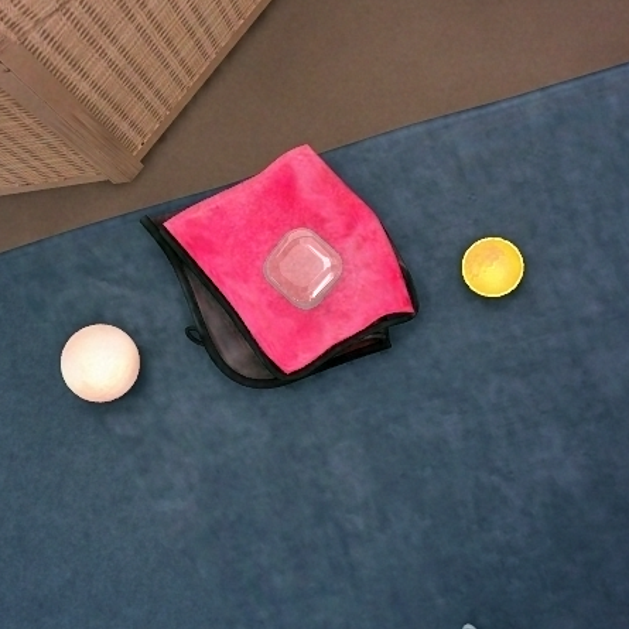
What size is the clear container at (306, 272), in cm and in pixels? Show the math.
Physical size ≈ 5.4 cm
Opposite edges: (277, 246), (330, 290)
Size in pixels = √((330 - 277)² + (290 - 246)²) = 69 px
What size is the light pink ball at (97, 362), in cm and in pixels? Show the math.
Physical size ≈ 6.2 cm
Opposite edges: (61, 362), (139, 362)
Size in pixels = 139 - 61 = 78 px
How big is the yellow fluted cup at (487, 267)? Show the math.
Physical size ≈ 4.6 cm
Opposite edges: (462, 267), (522, 267)
Size in pixels = 522 - 462 = 60 px
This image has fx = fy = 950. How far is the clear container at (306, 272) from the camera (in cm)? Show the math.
Distance from the camera = focal length · physical size / size in pixels = 950 · 5.4 / 69 = 74.3 cm
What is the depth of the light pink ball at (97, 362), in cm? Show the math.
Distance from the camera = focal length · physical size / size in pixels = 950 · 6.2 / 78 = 75.5 cm
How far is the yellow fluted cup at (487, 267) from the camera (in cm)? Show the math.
Distance from the camera = focal length · physical size / size in pixels = 950 · 4.6 / 60 = 72.8 cm
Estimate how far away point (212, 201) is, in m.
0.779
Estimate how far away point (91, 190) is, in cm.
164.4
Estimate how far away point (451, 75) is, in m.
1.553
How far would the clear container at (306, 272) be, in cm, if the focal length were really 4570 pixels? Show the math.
Distance from the camera = focal length · physical size / size in pixels = 4570 · 5.4 / 69 = 357.7 cm
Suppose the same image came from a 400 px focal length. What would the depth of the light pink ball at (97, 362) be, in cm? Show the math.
Distance from the camera = focal length · physical size / size in pixels = 400 · 6.2 / 78 = 31.8 cm
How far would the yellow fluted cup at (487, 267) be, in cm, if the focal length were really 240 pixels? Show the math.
Distance from the camera = focal length · physical size / size in pixels = 240 · 4.6 / 60 = 18.4 cm
